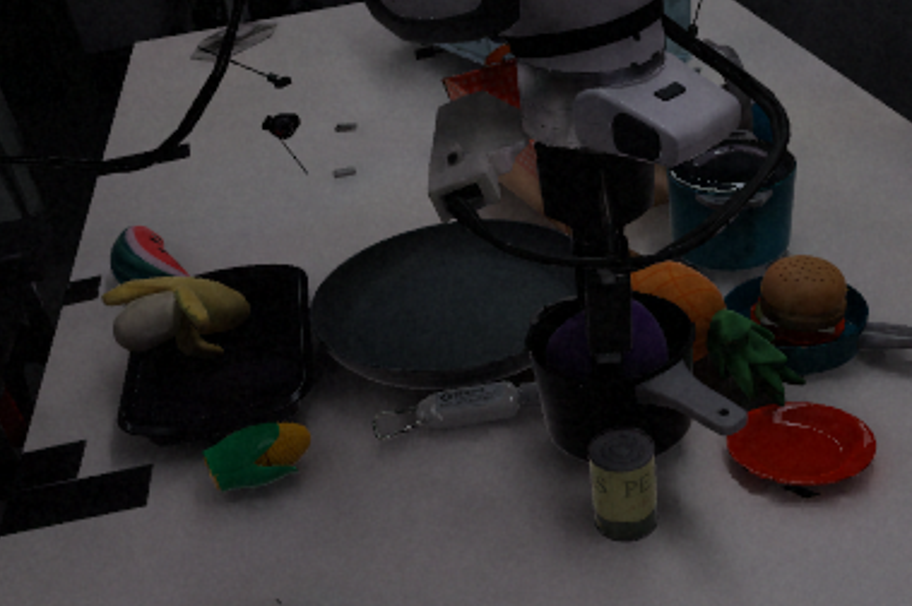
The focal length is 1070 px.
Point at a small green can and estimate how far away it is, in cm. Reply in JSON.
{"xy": [629, 467], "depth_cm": 66.3}
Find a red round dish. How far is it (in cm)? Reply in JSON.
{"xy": [824, 438], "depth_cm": 75.4}
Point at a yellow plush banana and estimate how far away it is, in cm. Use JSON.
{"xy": [193, 316], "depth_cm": 87.0}
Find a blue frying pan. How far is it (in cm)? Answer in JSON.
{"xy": [845, 347], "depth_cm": 81.0}
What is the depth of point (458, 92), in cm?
113.3
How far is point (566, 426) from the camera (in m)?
0.738
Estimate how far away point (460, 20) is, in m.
0.585
